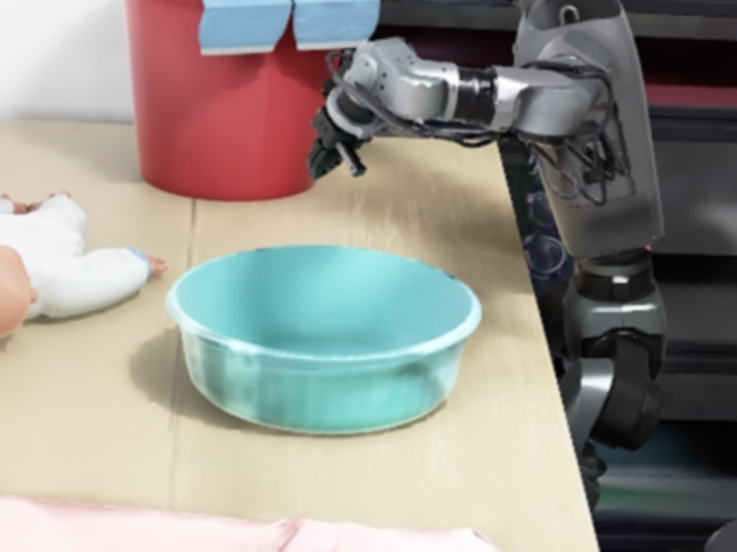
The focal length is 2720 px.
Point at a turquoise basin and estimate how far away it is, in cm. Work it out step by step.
Position in the image: (317, 306)
Endpoints: (183, 339), (465, 339)
Size in pixels = 465 - 183 = 282 px
Real size: about 28.9 cm
Distance from the camera = focal length * real size / size in pixels = 2720 * 28.9 / 282 = 278.8 cm
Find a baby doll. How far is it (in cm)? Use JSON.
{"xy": [50, 270], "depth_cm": 297.5}
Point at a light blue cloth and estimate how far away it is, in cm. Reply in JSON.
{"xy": [324, 4], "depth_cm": 333.7}
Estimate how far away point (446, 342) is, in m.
2.782
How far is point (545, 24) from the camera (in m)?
3.075
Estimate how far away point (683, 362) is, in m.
3.966
